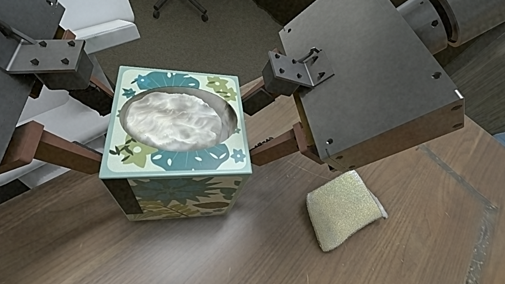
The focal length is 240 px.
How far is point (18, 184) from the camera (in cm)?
68.1
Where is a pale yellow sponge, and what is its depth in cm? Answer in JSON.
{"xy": [341, 218], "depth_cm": 31.8}
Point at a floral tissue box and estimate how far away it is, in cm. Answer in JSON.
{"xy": [140, 166], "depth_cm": 17.6}
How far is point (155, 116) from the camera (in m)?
0.20
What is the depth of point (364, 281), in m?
0.31
